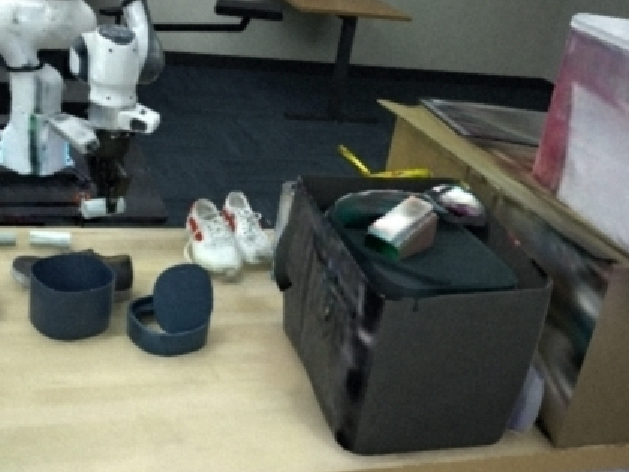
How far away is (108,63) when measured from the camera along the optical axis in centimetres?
158.2

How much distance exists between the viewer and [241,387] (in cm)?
144.5

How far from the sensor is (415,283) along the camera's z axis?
1.26 meters

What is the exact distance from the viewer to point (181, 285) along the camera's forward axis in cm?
148.2

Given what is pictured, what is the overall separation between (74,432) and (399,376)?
0.47 meters

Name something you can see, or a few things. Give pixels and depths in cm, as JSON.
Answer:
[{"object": "round container", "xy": [62, 301], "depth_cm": 143.8}, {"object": "dark grey container", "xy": [472, 292], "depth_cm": 128.6}]

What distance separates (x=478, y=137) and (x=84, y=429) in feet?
3.14

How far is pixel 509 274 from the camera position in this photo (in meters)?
1.35

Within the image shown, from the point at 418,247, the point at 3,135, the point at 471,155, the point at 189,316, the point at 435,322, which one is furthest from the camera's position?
the point at 3,135

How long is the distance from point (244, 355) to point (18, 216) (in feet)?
2.30

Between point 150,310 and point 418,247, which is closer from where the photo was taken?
point 418,247

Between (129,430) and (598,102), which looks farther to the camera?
(598,102)

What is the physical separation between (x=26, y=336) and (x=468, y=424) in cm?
73.1

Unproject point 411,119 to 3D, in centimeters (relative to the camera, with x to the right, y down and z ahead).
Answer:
(19.6, -23.8, 182.0)

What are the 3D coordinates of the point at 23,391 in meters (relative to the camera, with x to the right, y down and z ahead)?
(-0.440, 0.235, 1.332)

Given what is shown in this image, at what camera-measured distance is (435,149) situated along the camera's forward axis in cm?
178.4

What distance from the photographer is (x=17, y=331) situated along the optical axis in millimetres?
1474

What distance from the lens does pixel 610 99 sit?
1401 millimetres
